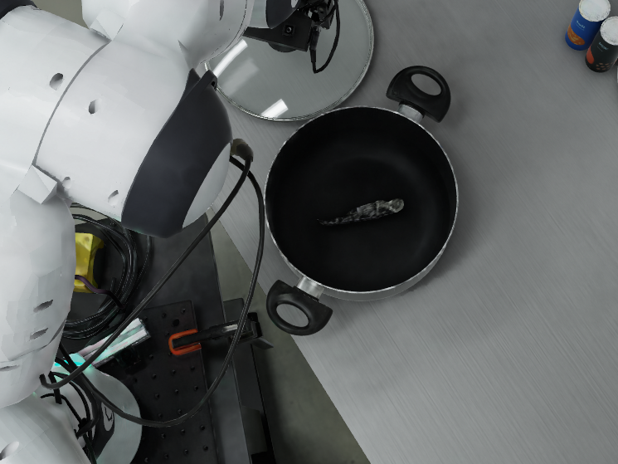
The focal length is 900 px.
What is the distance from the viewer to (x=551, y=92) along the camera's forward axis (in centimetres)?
124.9

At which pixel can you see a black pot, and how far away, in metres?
(410, 243), 1.209 metres

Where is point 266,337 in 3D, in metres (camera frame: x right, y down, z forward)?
(-0.099, 0.248, 2.115)

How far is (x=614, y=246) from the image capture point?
1.193m

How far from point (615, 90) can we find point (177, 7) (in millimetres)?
815

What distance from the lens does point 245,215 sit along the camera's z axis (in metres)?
1.237

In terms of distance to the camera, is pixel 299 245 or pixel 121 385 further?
pixel 299 245

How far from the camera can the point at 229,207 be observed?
1.241 m

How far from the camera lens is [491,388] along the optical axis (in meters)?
1.160

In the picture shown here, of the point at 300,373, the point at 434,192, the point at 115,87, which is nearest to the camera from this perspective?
the point at 115,87

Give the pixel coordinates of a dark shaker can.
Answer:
(600, 62)

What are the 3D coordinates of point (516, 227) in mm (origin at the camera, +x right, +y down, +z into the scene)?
(278, -6, 1207)

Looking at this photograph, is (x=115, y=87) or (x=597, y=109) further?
(x=597, y=109)

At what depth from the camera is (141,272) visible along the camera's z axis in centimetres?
118.4

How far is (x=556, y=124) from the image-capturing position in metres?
1.238

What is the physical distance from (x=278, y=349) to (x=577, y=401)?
3.430 ft

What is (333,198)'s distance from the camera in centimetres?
123.0

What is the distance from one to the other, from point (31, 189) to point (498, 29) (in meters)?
0.869

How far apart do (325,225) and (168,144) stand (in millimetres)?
655
